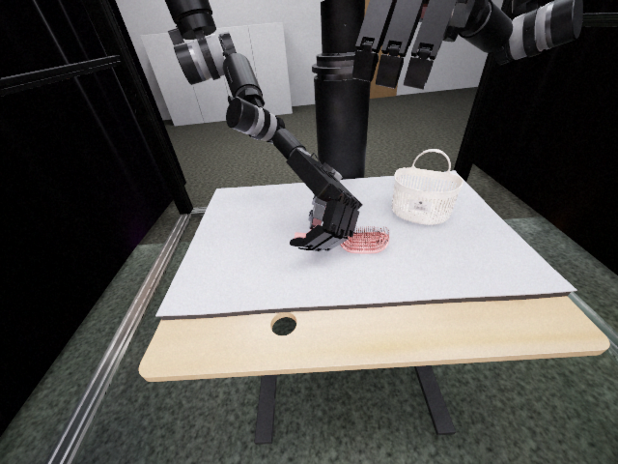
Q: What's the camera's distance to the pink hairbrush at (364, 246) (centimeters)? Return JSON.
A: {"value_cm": 61.4}
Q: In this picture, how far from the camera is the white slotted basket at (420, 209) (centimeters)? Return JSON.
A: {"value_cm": 64.7}
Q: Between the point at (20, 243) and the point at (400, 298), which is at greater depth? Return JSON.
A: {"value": "point at (20, 243)"}
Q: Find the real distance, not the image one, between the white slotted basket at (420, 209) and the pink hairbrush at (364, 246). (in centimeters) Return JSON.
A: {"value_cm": 17.3}
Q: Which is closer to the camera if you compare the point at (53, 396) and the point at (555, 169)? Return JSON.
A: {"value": "point at (53, 396)"}
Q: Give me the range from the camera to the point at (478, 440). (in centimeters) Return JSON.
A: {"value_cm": 86.5}
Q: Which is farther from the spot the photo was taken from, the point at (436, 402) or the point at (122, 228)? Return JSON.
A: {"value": "point at (122, 228)"}
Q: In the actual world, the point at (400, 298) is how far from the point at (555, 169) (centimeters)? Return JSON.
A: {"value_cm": 168.0}
